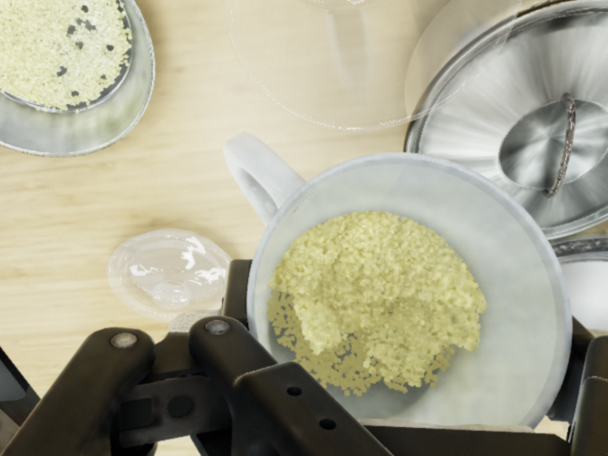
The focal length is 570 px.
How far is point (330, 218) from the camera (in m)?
0.174
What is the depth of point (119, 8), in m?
0.272
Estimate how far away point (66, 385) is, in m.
0.097
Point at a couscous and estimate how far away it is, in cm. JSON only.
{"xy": [92, 56], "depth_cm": 28.5}
